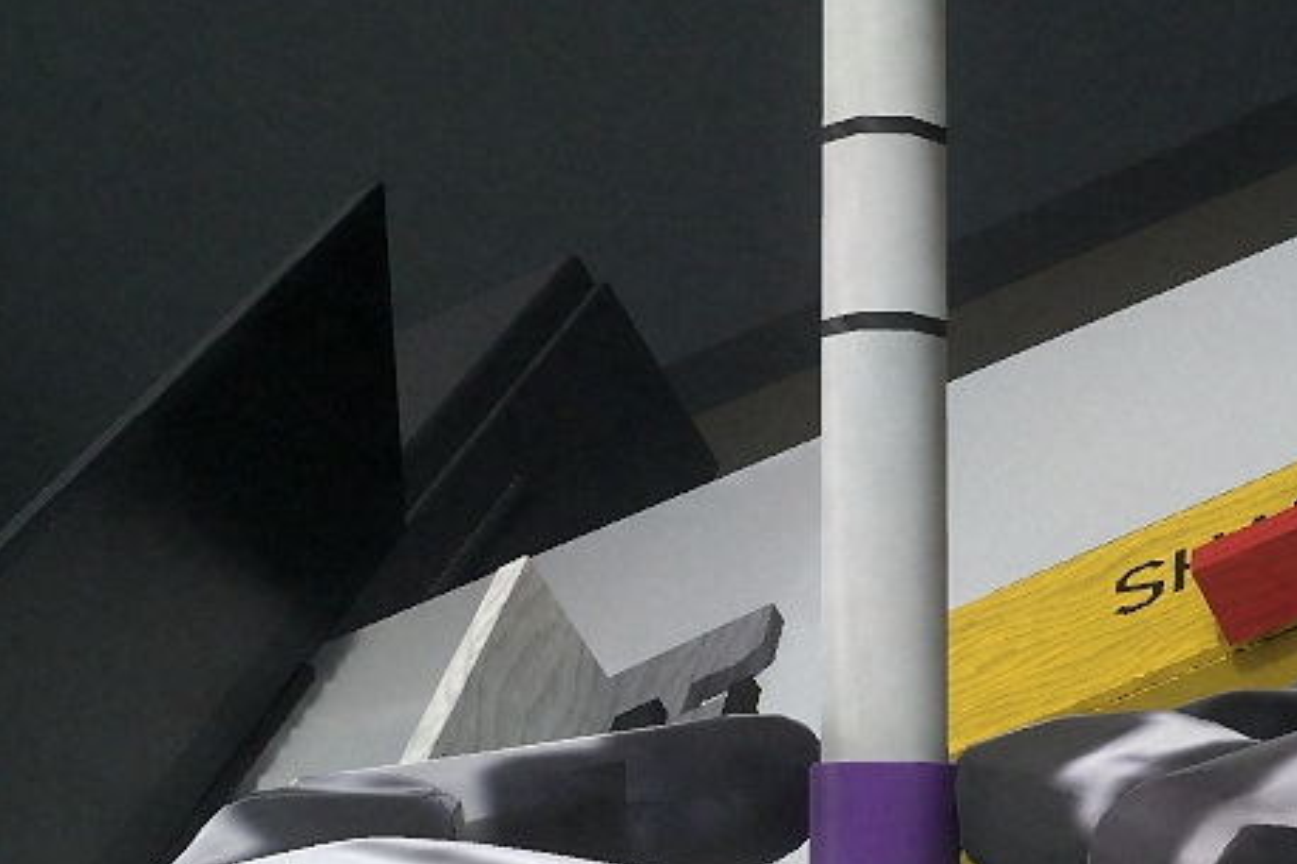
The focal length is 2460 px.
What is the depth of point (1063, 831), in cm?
17.6
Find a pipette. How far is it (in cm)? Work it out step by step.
Pixel: (867, 296)
Opposite edges: (821, 434), (948, 434)
Size in the image = 948 − 821 = 127 px
Actual size ≈ 1.0 cm
Depth = focal length × actual size ÷ size in the image = 2460 × 1.0 ÷ 127 = 19.4 cm
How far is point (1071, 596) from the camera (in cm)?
65.4
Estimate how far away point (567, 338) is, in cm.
202.2
